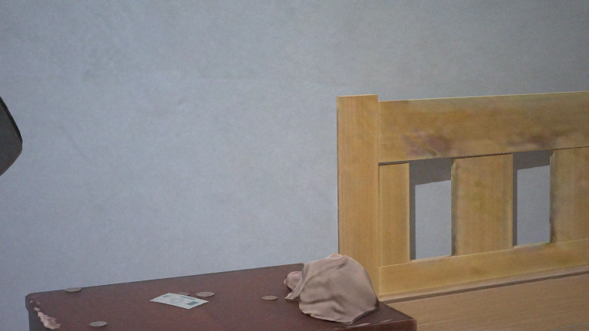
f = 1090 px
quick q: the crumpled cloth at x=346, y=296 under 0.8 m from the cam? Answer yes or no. no
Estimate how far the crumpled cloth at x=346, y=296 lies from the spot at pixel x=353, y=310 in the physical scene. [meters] 0.02 m
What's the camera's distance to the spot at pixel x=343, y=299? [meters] 1.30 m
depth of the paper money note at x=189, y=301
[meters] 1.37 m
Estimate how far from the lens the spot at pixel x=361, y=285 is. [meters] 1.32 m
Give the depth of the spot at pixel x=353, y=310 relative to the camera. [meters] 1.30 m
